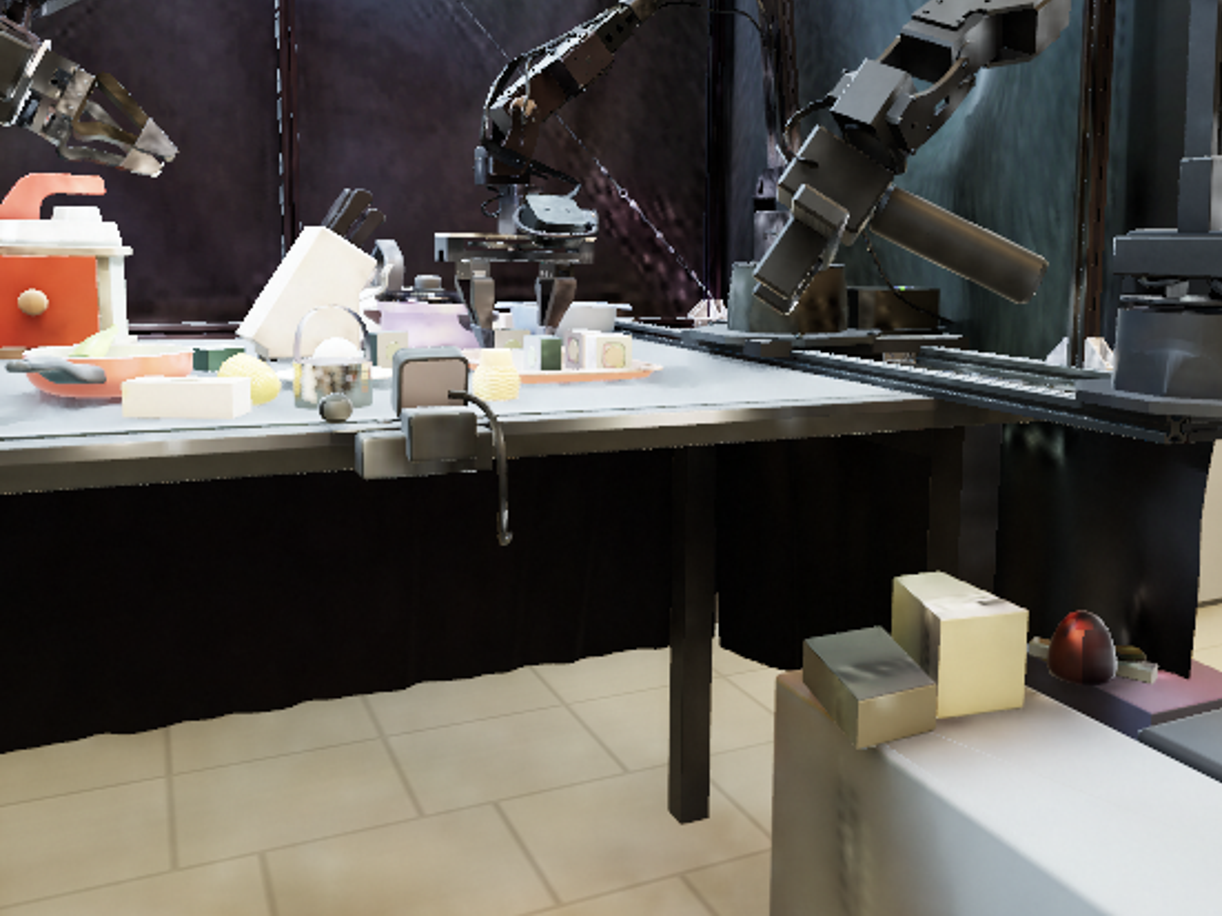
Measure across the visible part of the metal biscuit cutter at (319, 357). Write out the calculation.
Physical size ≈ 5.5 cm
Edges: (292, 357), (370, 357)
Size in the image = 370 − 292 = 78 px
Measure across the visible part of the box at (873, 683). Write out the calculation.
Physical size ≈ 9.4 cm
Edges: (816, 698), (923, 672)
Size in the image = √((923 − 816)² + (698 − 672)²) = 110 px
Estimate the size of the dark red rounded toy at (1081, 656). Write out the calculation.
Physical size ≈ 6.5 cm
Edges: (1081, 609), (1081, 684)
Size in the image = 684 − 609 = 75 px
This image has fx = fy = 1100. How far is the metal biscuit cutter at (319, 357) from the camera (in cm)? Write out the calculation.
Distance = focal length × physical size / size in the image = 1100 × 5.5 / 78 = 77.6 cm
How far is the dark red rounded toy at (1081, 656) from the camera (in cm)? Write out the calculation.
Distance = focal length × physical size / size in the image = 1100 × 6.5 / 75 = 95.3 cm
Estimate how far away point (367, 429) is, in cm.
70.7
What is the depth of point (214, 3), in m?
1.331
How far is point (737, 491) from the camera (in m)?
1.680
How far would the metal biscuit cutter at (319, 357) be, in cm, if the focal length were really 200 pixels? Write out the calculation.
Distance = focal length × physical size / size in the image = 200 × 5.5 / 78 = 14.1 cm
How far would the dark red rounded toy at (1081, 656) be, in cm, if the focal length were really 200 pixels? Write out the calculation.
Distance = focal length × physical size / size in the image = 200 × 6.5 / 75 = 17.3 cm
